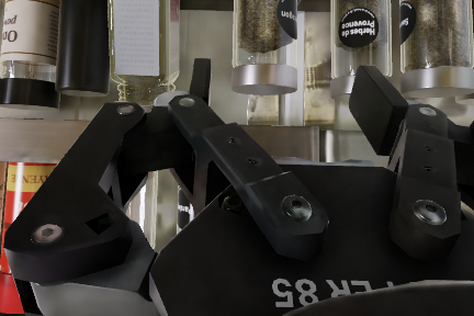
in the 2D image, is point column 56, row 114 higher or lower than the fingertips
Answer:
Lower.
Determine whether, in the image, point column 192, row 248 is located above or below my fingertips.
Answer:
Below.
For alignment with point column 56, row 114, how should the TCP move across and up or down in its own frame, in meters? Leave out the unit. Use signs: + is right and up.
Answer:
-0.158, -0.085
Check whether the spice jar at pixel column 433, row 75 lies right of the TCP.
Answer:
Yep.
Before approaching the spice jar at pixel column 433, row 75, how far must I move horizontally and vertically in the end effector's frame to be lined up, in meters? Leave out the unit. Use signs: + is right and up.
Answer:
0.103, -0.024
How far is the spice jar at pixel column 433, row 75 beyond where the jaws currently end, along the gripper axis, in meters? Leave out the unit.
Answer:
0.053
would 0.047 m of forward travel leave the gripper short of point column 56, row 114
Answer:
Yep.
